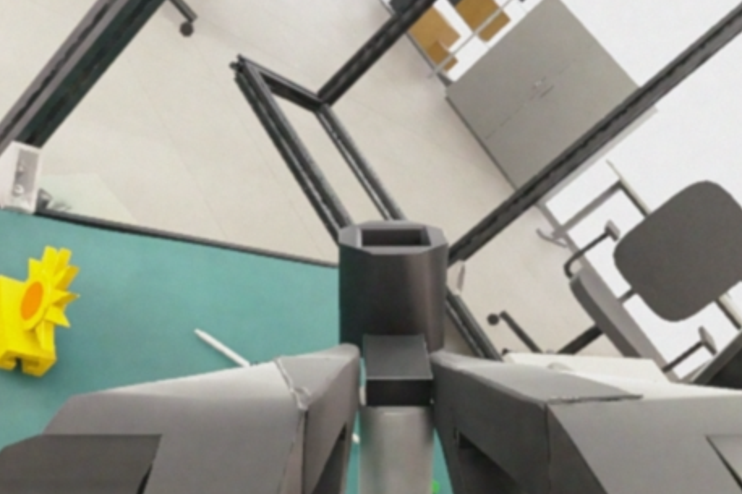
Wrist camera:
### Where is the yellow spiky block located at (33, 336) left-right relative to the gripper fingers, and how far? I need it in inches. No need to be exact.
7 in to the left.

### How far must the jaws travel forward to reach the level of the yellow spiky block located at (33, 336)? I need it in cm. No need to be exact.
22 cm.

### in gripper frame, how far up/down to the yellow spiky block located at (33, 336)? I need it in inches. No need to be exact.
4 in down.

